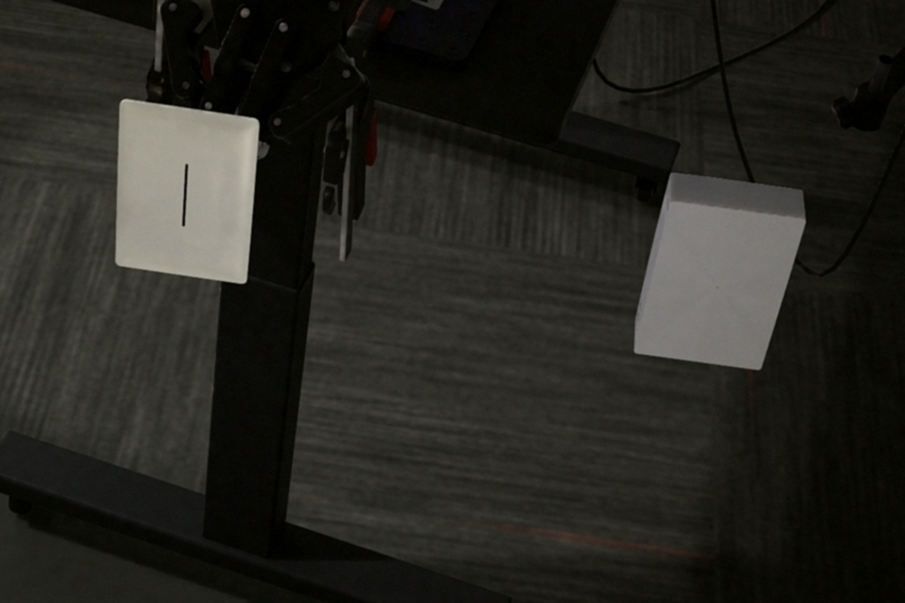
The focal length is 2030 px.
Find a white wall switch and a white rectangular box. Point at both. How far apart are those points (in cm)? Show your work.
White wall switch: at (204, 194), depth ~ 112.9 cm
White rectangular box: at (715, 251), depth ~ 112.1 cm
Offset across the image ~ 28.4 cm
Depth offset = 112.9 - 112.1 = 0.8 cm
Distance = sqrt(offset across the image**2 + depth offset**2) = sqrt(28.4**2 + 0.8**2) = 28.4 cm
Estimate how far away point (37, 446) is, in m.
2.280
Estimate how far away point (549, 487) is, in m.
2.448
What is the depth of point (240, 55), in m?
1.161
